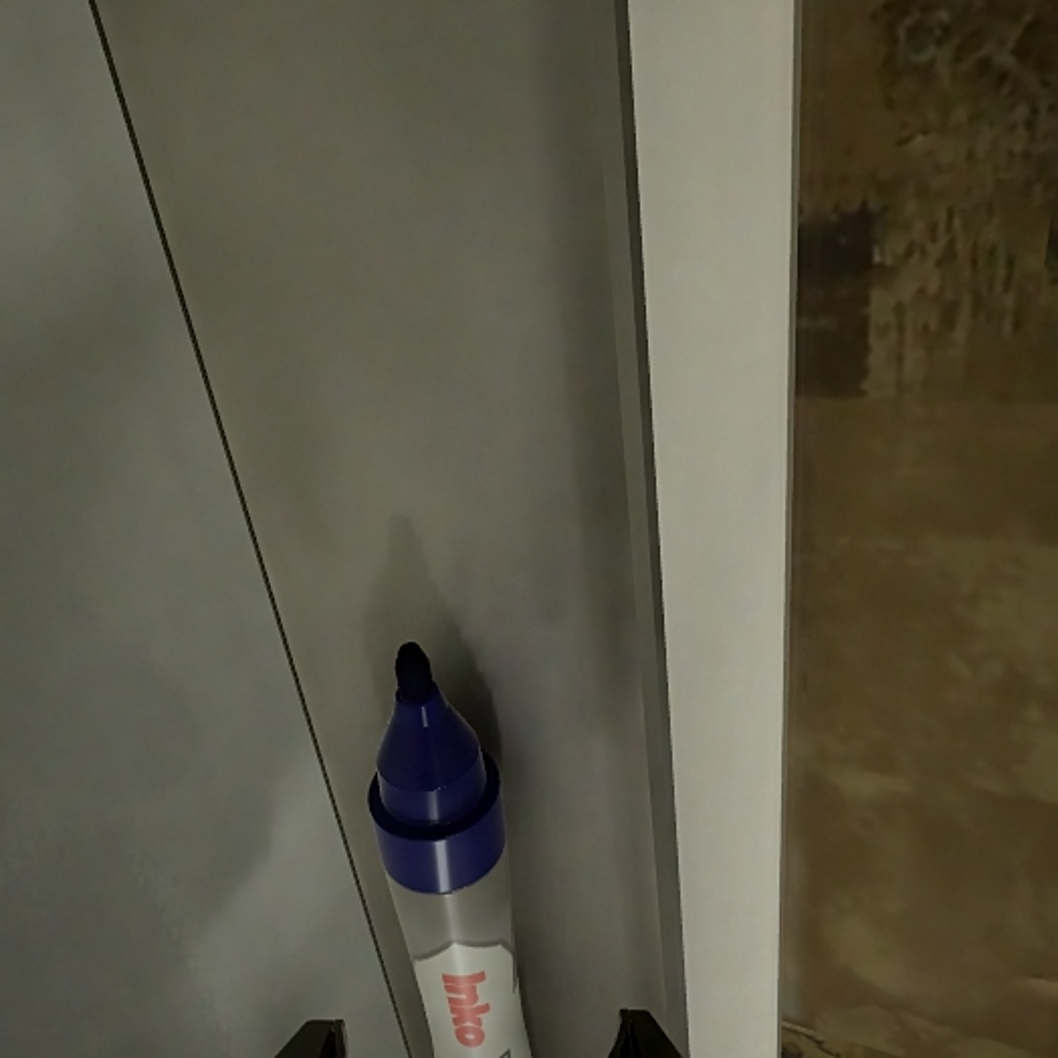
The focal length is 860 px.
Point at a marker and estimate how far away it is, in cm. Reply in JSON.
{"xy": [439, 776], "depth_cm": 10.4}
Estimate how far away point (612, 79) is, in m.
0.065
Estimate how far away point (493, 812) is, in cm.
10.9
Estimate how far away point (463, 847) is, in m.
0.106
